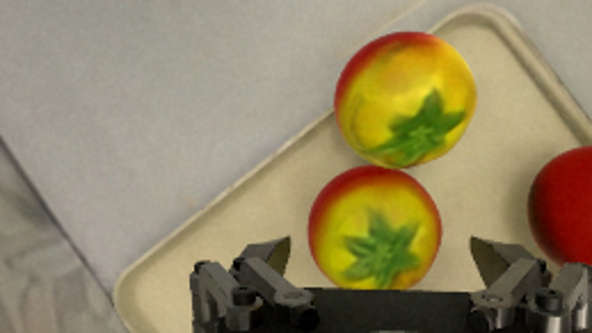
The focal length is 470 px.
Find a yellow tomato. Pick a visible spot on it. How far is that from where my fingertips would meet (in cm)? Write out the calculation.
Where the fingertips would meet: pixel (378, 239), depth: about 23.6 cm
Yellow tomato: pixel (408, 115), depth: about 22.1 cm
Ahead = object depth - fingertip depth = 22.1 - 23.6 = -1.5 cm
Right of the fingertips: about 1.2 cm
Down from the fingertips: about -6.1 cm
Total distance = sqrt(ahead^2 + right^2 + down^2) = sqrt((-1.5)^2 + 1.2^2 + (-6.1)^2) = 6.4 cm
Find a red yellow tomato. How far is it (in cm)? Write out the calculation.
Position in the image: (387, 252)
Opposite edges: (306, 226), (442, 226)
Apparent size = 442 - 306 = 136 px
Physical size: about 7.1 cm
Distance from the camera = focal length * physical size / apparent size = 470 * 7.1 / 136 = 24.5 cm
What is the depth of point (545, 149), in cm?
27.9
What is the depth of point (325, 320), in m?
0.12
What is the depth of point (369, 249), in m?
0.23
